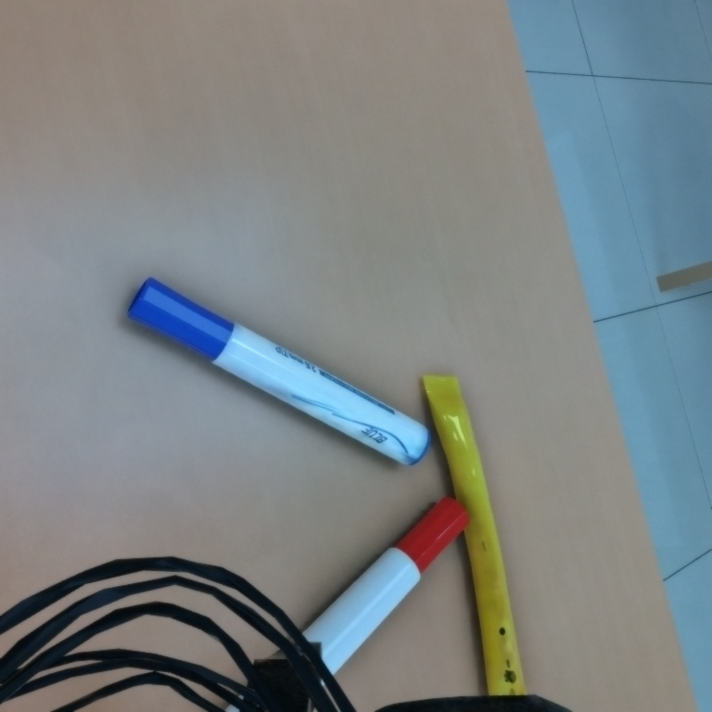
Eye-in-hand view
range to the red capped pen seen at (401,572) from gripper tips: 10.2 cm
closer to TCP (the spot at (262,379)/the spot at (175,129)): The spot at (262,379)
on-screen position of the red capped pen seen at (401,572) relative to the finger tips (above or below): Above
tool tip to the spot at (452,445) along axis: 13.3 cm
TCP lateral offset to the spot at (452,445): Right by 3.5 cm
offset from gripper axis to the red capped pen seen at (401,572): Right by 1.0 cm; down by 2.3 cm
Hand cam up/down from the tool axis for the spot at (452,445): Up
